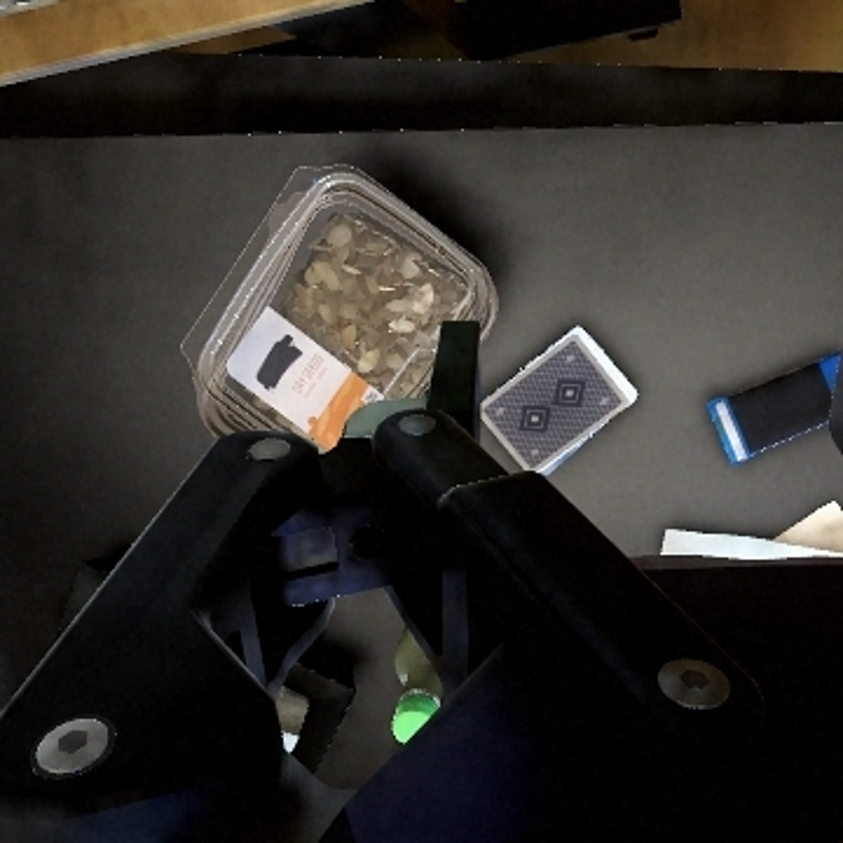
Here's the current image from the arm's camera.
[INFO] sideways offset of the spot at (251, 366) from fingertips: 7.3 inches to the left
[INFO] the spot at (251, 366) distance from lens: 22.2 inches
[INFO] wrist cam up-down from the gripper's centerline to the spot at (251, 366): 6.8 inches down
